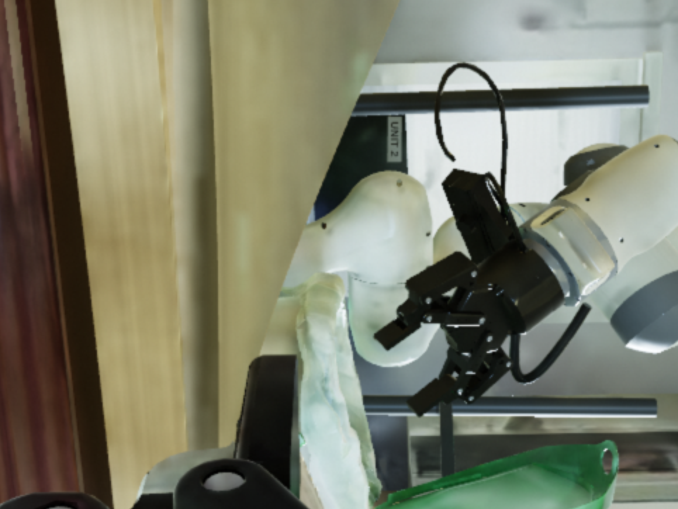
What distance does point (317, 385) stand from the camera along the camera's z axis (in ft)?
2.378

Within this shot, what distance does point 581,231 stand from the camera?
840mm

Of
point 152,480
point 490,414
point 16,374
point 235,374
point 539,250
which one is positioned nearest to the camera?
point 152,480

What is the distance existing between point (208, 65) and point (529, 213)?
1081 mm

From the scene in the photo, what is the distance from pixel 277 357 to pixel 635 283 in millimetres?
857

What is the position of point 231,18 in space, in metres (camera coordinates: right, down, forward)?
(-0.031, -0.067, 0.296)

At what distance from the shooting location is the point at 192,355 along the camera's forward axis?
0.940 feet

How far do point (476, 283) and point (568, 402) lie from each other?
32.76 inches

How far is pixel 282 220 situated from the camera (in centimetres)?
26.5

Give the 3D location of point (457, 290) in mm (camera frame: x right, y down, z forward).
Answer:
(103, 31, 886)

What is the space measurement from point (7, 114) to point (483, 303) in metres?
0.675

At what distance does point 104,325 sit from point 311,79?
0.082 meters

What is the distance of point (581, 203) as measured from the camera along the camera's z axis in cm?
90.2

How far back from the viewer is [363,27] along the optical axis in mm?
249

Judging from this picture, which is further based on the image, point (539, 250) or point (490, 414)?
point (490, 414)

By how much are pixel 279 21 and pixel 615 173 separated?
2.276 ft

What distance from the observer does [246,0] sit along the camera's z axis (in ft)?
0.933

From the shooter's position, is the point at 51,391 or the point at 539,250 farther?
the point at 539,250

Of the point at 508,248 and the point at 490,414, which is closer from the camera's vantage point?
the point at 508,248

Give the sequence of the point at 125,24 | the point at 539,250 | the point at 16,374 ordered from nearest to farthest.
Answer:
the point at 125,24 → the point at 16,374 → the point at 539,250

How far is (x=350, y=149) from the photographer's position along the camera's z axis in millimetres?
1614

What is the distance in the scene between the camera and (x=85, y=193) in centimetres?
25.1

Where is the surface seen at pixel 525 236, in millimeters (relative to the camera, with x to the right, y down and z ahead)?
(168, -16, 919)
